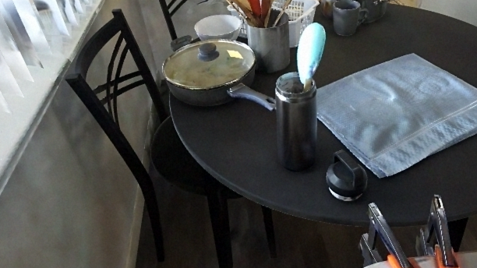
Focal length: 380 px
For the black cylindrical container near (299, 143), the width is 0.081 m.
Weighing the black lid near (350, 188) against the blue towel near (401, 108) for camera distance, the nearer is the black lid.
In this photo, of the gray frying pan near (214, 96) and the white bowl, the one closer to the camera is the gray frying pan.
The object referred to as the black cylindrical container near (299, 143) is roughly 0.220 m long.
